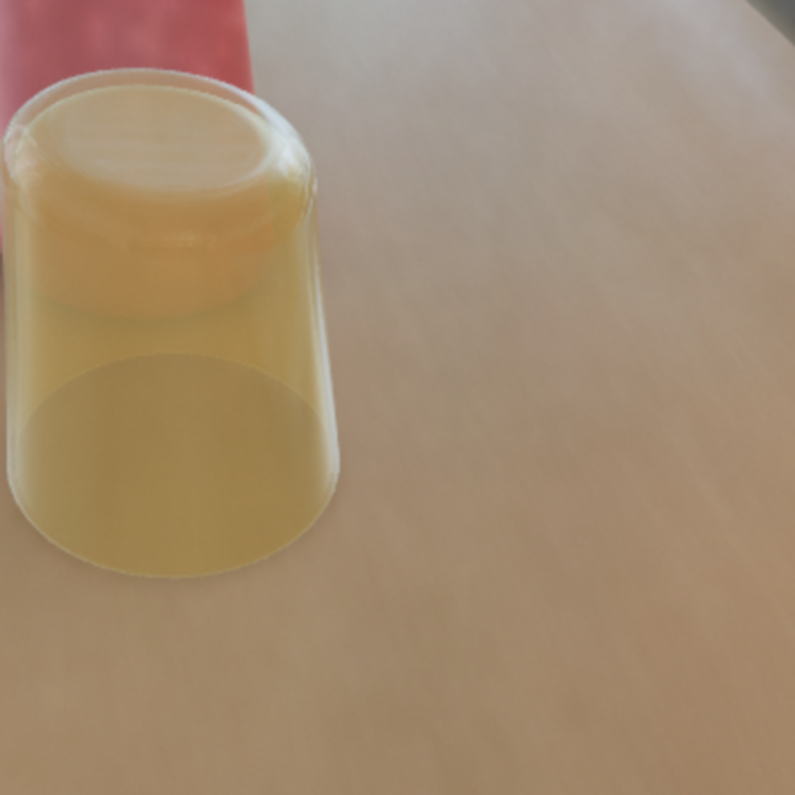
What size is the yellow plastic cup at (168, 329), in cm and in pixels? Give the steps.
Actual size ≈ 10.0 cm
Edge pixels: (161, 70), (176, 577)
Size in pixels = √((176 - 161)² + (577 - 70)²) = 507 px
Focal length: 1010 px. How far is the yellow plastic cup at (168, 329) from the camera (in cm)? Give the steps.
Depth = focal length × actual size / size in pixels = 1010 × 10.0 / 507 = 19.9 cm
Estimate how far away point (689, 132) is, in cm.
40.6
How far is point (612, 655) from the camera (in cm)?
23.0
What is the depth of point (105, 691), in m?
0.199
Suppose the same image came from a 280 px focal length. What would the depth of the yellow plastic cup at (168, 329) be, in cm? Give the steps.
Depth = focal length × actual size / size in pixels = 280 × 10.0 / 507 = 5.5 cm
